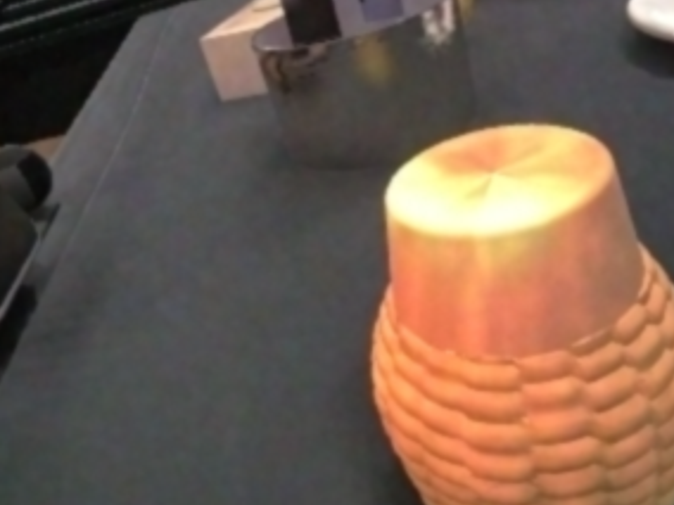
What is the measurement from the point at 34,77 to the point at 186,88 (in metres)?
0.533

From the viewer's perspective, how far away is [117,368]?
126 mm

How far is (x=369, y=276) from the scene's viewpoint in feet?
0.422

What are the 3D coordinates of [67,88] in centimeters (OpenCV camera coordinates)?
(-29.2, -18.0, 74.2)

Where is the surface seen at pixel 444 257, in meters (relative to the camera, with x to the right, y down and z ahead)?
(0.010, 0.000, 0.061)

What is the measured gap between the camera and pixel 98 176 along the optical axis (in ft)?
0.729

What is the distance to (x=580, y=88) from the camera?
6.90 inches

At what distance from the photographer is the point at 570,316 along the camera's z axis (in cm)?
6.1

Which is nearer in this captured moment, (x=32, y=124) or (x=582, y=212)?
(x=582, y=212)

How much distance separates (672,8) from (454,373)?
0.558ft

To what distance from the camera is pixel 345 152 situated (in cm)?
16.8

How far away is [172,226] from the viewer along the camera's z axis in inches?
6.76

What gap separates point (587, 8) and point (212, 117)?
13.7cm

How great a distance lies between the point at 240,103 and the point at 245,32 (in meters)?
0.025

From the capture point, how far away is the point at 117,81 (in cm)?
33.7
